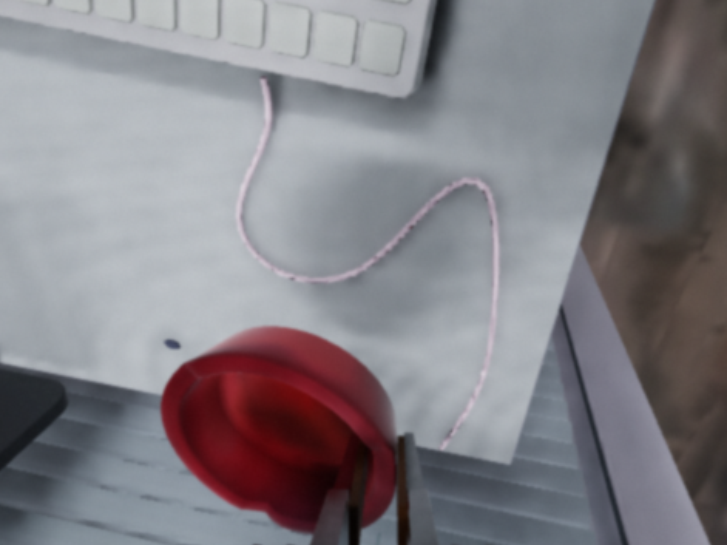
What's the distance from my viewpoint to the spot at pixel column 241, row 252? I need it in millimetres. 259mm.
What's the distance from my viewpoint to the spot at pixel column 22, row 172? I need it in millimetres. 267mm.
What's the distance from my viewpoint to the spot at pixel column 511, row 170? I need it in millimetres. 200mm.
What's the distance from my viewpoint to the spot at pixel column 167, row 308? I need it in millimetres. 294mm.
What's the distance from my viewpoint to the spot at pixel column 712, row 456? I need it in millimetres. 1162mm.
